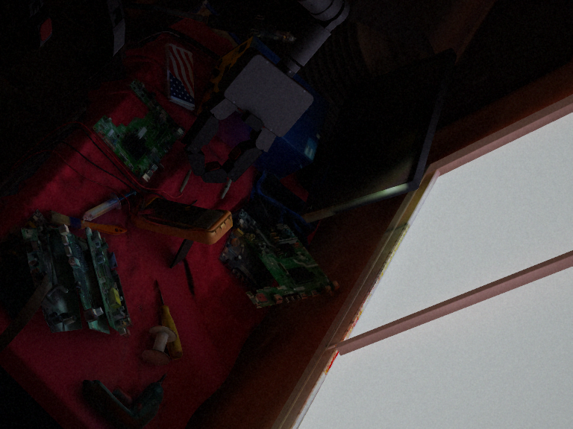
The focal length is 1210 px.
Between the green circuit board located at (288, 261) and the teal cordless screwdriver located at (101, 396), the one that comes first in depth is the teal cordless screwdriver.
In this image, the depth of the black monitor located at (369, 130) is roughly 9.1 feet.
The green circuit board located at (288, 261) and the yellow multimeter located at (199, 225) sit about 1.0 feet from each other.
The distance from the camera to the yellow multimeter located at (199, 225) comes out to 7.7 feet.
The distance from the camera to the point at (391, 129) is 8.9 feet.
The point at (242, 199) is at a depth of 8.8 feet.
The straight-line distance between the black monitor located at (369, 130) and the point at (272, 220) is 1.0 feet.
